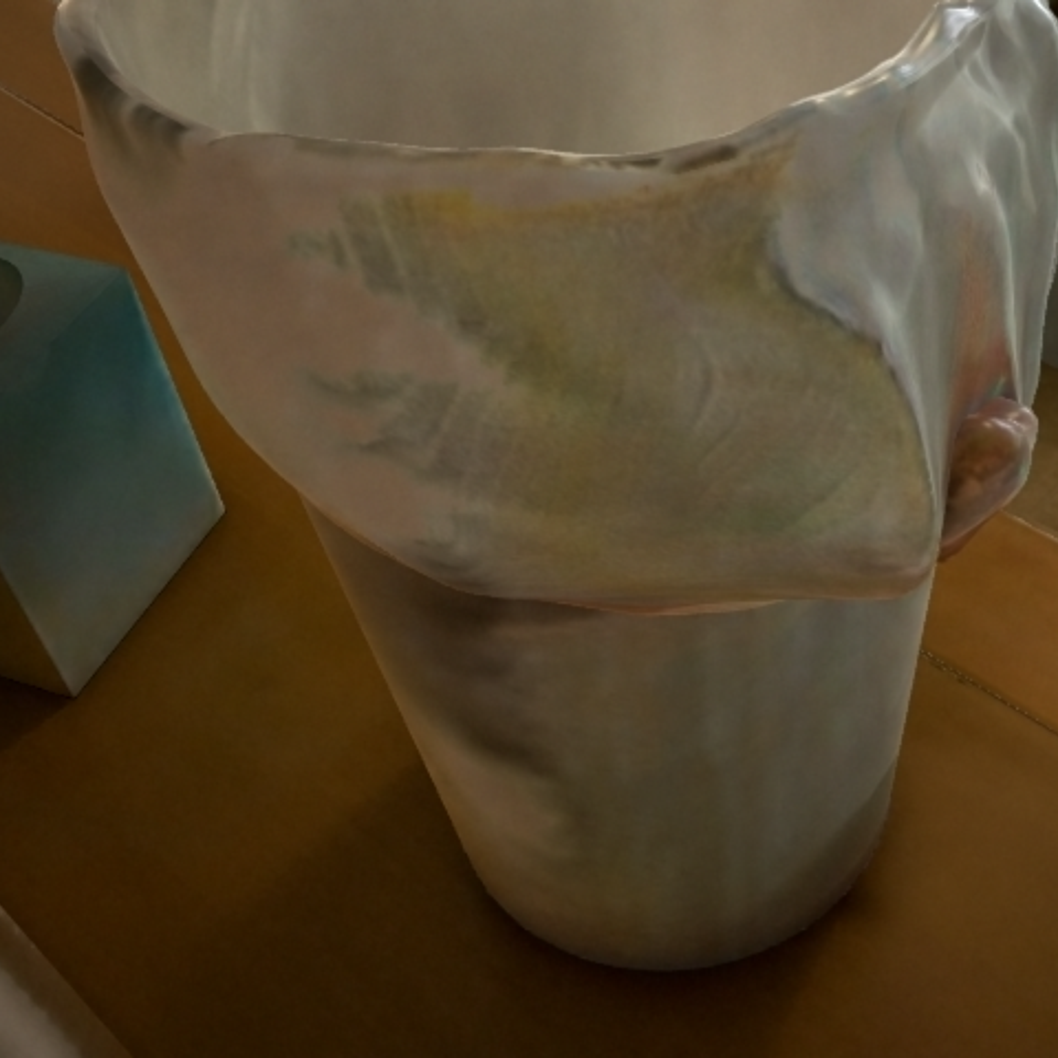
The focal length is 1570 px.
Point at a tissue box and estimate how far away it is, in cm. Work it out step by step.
Pixel: (76, 499)
Edge pixels: (30, 246), (30, 685)
Size in pixels = 685 − 246 = 439 px
True size ≈ 16.9 cm
Depth = focal length × true size / size in pixels = 1570 × 16.9 / 439 = 60.4 cm
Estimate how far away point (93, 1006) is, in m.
0.521
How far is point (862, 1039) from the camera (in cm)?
49.5
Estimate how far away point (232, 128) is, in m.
0.376
